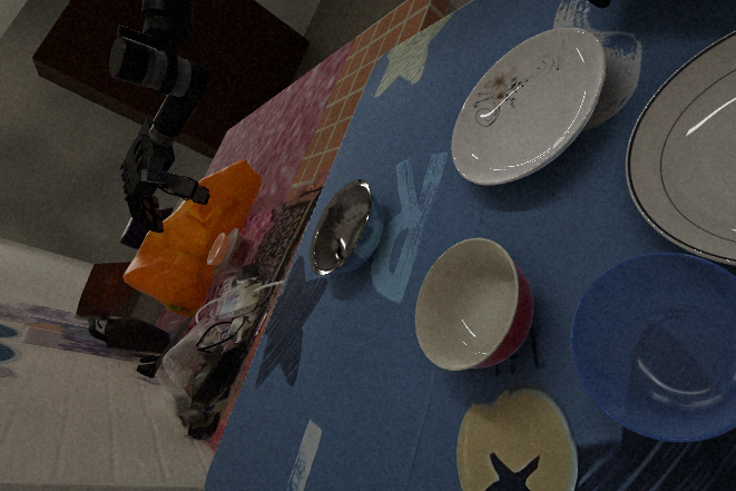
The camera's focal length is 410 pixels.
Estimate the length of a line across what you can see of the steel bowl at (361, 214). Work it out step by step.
Physical size ≈ 12.5 cm
Edges: (327, 274), (370, 187)
Size in pixels = √((370 - 327)² + (274 - 187)²) = 97 px
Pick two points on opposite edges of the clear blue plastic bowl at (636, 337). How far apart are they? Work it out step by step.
Physical size ≈ 9.7 cm
Edges: (673, 252), (673, 441)
Size in pixels = 441 - 252 = 189 px
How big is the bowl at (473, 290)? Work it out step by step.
Physical size ≈ 10.3 cm
Edges: (474, 238), (474, 368)
Size in pixels = 368 - 238 = 130 px
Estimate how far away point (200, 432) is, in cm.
86.5
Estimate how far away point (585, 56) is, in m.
0.376
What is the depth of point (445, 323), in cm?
35.8
